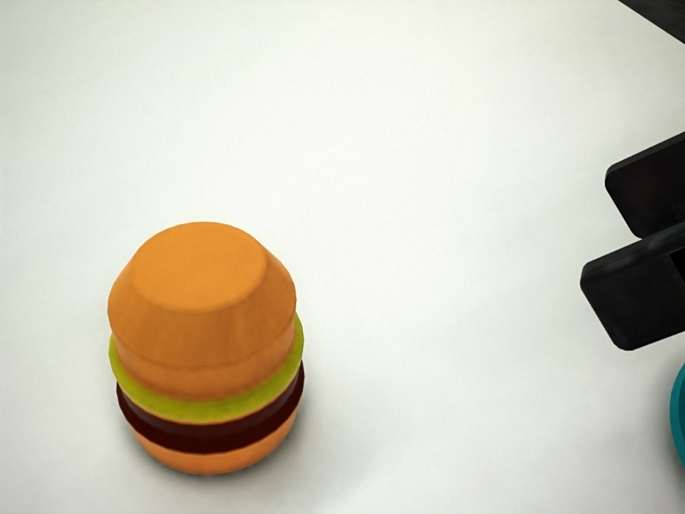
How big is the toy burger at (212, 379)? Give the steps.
True size ≈ 6.9 cm
Edges: (183, 223), (229, 471)
Size in pixels = √((229 − 183)² + (471 − 223)²) = 252 px
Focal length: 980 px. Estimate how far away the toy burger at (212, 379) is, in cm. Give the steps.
Distance = focal length × true size ÷ size in pixels = 980 × 6.9 ÷ 252 = 26.8 cm
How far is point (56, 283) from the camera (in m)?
0.333
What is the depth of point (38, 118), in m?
0.406
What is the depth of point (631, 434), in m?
0.289
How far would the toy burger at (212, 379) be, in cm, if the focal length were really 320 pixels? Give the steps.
Distance = focal length × true size ÷ size in pixels = 320 × 6.9 ÷ 252 = 8.8 cm
